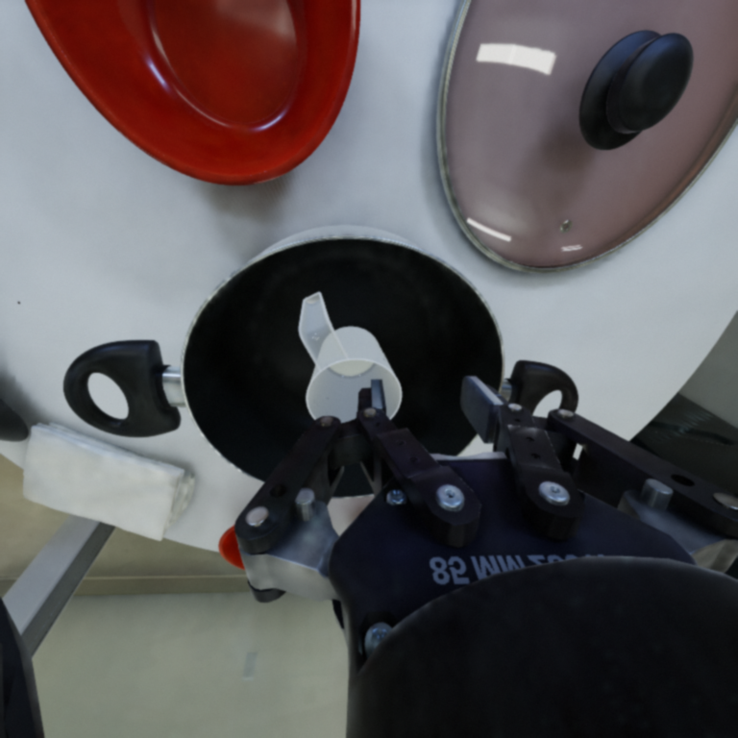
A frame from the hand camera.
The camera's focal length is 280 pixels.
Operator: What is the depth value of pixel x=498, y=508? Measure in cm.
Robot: roughly 7.7 cm
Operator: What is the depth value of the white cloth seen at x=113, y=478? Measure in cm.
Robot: roughly 35.2 cm
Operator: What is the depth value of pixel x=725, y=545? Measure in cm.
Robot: roughly 7.3 cm
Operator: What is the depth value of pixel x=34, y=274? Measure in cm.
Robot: roughly 24.8 cm
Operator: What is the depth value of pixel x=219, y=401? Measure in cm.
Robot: roughly 25.6 cm
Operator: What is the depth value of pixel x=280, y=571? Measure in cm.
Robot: roughly 7.3 cm
